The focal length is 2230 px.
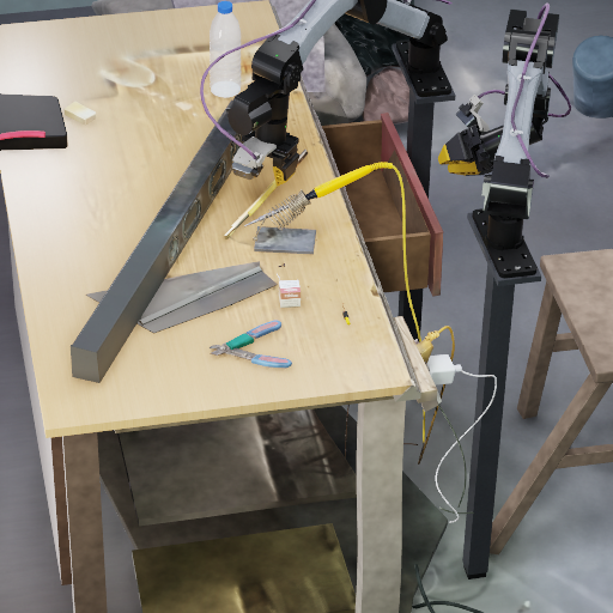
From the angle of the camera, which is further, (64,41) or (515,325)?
(515,325)

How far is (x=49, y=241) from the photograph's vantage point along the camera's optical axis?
13.301 feet

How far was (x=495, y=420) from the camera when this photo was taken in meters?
4.276

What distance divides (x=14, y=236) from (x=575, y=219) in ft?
6.215

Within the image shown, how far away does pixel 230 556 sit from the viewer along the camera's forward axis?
4359 mm

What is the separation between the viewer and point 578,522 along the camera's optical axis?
4.679 meters

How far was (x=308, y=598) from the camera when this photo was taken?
4272 mm

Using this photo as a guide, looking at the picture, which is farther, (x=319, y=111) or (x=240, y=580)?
(x=319, y=111)

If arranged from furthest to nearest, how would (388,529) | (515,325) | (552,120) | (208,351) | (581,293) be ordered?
(552,120), (515,325), (581,293), (388,529), (208,351)

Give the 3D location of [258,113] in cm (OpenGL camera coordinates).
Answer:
(-8.7, 34.8, -401.1)

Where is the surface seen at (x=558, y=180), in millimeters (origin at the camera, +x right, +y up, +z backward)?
(641, 321, -5660)

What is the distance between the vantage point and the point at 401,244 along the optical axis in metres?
4.308

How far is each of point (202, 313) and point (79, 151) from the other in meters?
0.560

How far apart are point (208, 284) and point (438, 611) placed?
0.939 metres

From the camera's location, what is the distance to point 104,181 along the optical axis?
4205mm

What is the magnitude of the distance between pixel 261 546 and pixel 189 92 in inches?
35.98

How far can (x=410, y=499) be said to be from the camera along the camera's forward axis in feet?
15.411
